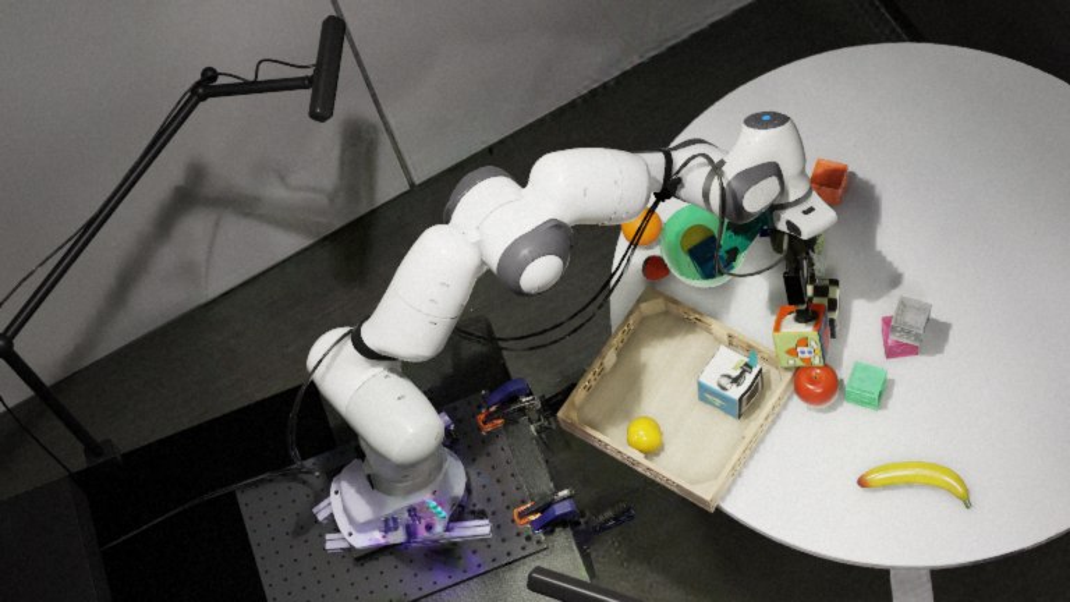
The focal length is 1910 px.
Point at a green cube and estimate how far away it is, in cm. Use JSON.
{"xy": [867, 386], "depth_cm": 311.6}
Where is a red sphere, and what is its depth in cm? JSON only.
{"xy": [822, 381], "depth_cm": 310.8}
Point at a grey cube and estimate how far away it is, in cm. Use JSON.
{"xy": [906, 325], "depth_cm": 309.5}
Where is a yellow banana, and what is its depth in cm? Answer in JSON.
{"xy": [923, 468], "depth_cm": 304.9}
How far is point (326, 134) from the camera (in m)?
4.046
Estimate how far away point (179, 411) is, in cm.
420.0
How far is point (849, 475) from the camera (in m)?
3.105
